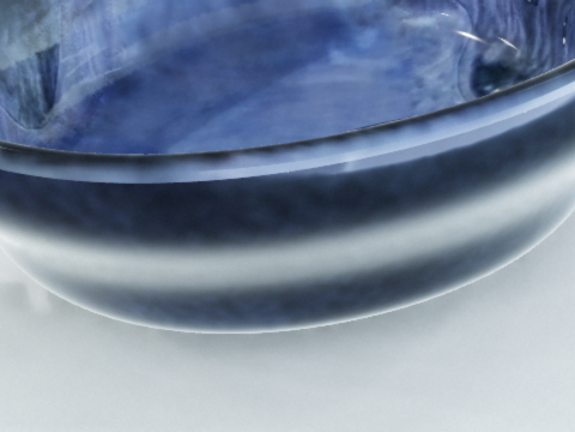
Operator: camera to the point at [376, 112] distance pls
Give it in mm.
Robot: 404
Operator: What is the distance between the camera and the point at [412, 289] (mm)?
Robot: 322
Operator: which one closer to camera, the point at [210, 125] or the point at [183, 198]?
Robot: point at [183, 198]
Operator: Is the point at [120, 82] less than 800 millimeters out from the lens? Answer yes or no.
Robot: Yes.
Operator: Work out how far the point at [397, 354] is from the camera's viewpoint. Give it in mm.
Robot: 342
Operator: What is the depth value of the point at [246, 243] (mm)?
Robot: 287
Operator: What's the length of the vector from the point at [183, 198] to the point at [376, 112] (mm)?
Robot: 132
